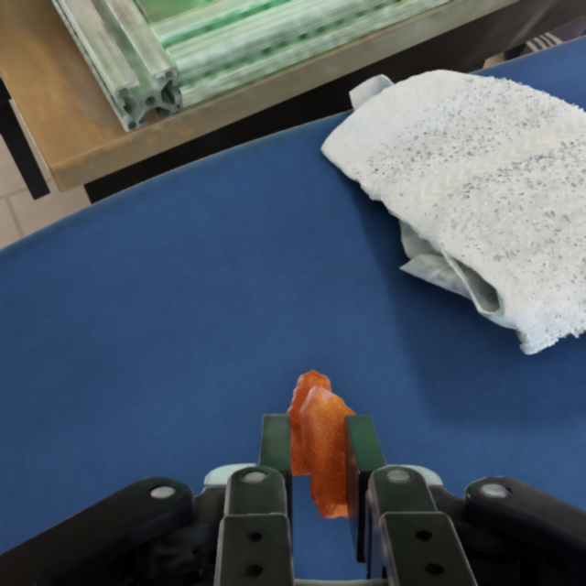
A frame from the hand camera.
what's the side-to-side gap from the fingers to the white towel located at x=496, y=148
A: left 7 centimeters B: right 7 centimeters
B
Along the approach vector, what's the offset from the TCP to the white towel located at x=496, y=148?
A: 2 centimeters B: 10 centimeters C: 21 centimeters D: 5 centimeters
B
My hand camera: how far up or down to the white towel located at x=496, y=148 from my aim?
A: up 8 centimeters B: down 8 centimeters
A
